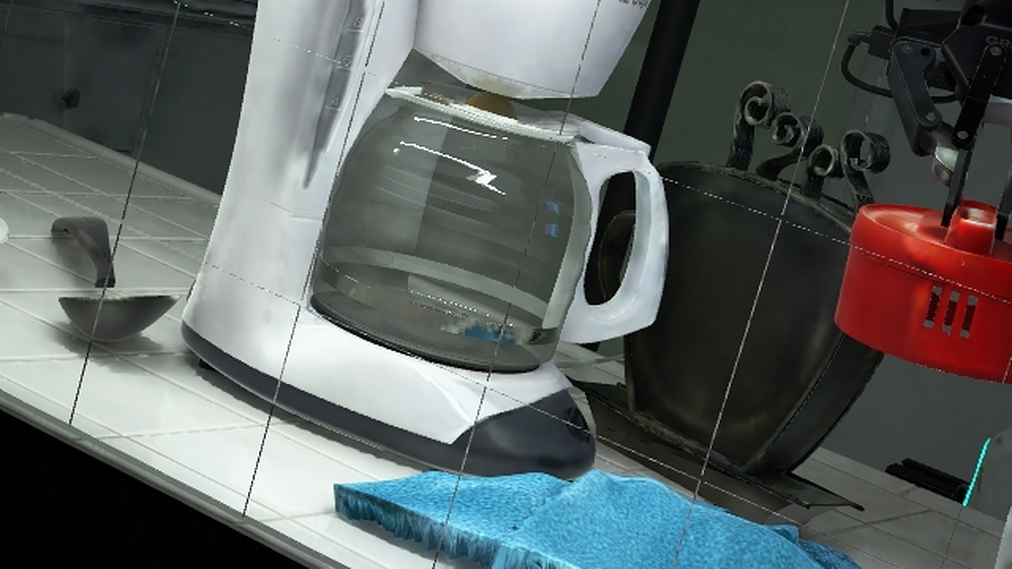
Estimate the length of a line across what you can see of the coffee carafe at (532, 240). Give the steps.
True size ≈ 20.4 cm
Endpoints: (335, 191), (665, 274)
Apparent size = √((665 − 335)² + (274 − 191)²) = 340 px
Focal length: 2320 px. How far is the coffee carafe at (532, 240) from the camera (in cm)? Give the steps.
Depth = focal length × true size / apparent size = 2320 × 20.4 / 340 = 139.2 cm
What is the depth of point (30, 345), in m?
1.297
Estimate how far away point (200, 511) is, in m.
1.095
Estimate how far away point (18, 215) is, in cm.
161.9
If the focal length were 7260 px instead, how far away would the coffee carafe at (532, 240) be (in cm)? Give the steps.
Depth = focal length × true size / apparent size = 7260 × 20.4 / 340 = 435.6 cm
